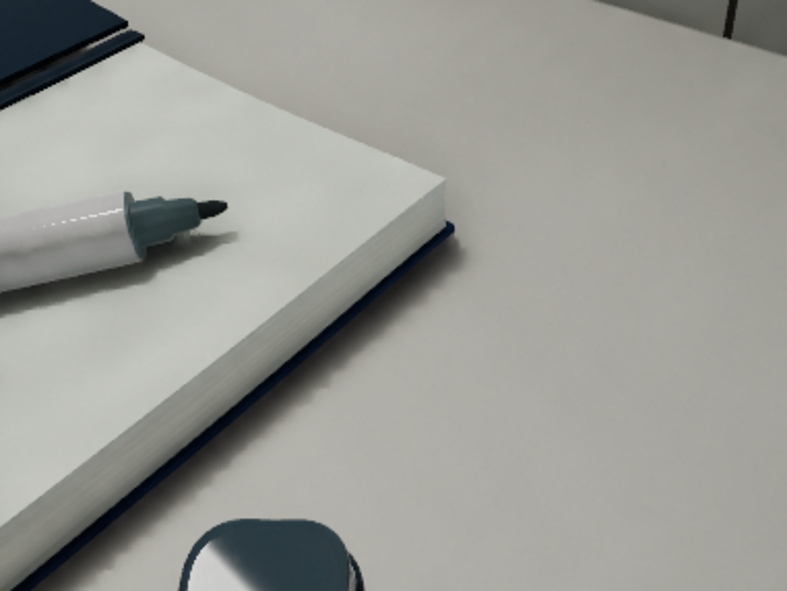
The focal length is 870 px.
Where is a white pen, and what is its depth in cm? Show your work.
Pixel: (110, 222)
Opposite edges: (54, 204), (69, 276)
Span in the image = √((69 - 54)² + (276 - 204)²) = 74 px
Real span ≈ 1.7 cm
Depth = focal length · real span / span in the image = 870 · 1.7 / 74 = 20.0 cm
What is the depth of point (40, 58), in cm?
28.3
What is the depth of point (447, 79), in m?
0.294
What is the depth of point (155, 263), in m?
0.206
